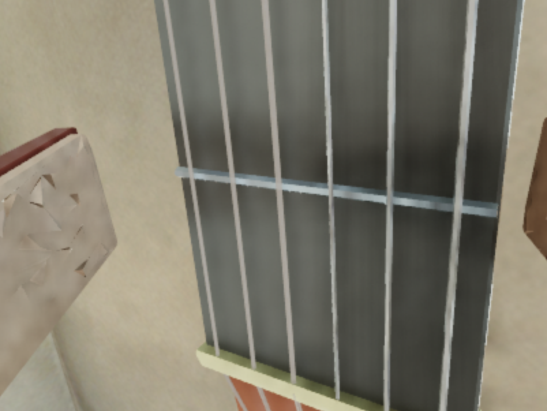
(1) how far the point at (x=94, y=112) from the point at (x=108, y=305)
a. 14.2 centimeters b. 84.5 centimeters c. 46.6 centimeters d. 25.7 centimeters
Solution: a
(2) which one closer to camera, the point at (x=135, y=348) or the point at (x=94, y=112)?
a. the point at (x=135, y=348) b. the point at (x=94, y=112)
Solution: b
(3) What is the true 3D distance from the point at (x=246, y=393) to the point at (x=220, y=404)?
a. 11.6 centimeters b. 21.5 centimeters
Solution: b
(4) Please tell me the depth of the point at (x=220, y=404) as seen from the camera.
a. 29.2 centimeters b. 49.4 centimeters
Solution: a
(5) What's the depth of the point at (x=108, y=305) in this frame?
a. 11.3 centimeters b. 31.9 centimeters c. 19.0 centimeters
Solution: b
